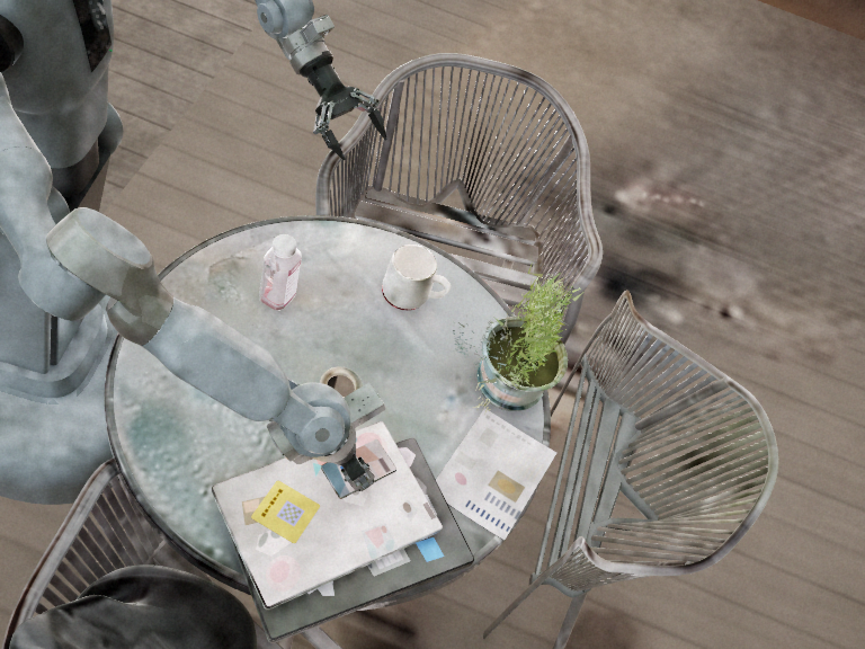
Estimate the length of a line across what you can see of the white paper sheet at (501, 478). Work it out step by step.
True span: about 15.3 cm
Edges: (456, 450), (530, 496)
Span in the image = sqrt((530 - 456)^2 + (496 - 450)^2) = 87 px
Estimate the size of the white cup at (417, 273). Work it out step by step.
True span: about 12.0 cm
Edges: (384, 293), (437, 262)
Span in the image = sqrt((437 - 384)^2 + (293 - 262)^2) = 61 px
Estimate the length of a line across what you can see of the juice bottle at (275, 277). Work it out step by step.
True span: about 6.6 cm
Edges: (261, 276), (297, 280)
Span in the image = sqrt((297 - 261)^2 + (280 - 276)^2) = 36 px
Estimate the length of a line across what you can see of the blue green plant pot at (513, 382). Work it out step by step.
True span: about 15.1 cm
Edges: (483, 340), (564, 345)
Span in the image = sqrt((564 - 483)^2 + (345 - 340)^2) = 81 px
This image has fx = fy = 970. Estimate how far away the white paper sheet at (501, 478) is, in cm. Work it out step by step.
Depth = focal length * true span / span in the image = 970 * 15.3 / 87 = 170.6 cm
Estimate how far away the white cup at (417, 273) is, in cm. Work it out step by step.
Depth = focal length * true span / span in the image = 970 * 12.0 / 61 = 190.8 cm
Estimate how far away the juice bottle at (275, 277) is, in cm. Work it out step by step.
Depth = focal length * true span / span in the image = 970 * 6.6 / 36 = 177.8 cm
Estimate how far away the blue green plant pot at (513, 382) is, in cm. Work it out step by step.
Depth = focal length * true span / span in the image = 970 * 15.1 / 81 = 180.8 cm
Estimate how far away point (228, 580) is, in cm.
150.9
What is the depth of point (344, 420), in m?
1.256
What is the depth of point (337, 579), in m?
1.505
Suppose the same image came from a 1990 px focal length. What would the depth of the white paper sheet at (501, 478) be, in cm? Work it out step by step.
Depth = focal length * true span / span in the image = 1990 * 15.3 / 87 = 350.0 cm
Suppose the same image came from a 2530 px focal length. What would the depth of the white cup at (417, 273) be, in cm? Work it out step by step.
Depth = focal length * true span / span in the image = 2530 * 12.0 / 61 = 497.7 cm
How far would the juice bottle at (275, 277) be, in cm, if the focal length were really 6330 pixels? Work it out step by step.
Depth = focal length * true span / span in the image = 6330 * 6.6 / 36 = 1160.5 cm
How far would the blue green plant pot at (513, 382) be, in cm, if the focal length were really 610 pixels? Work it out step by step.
Depth = focal length * true span / span in the image = 610 * 15.1 / 81 = 113.7 cm
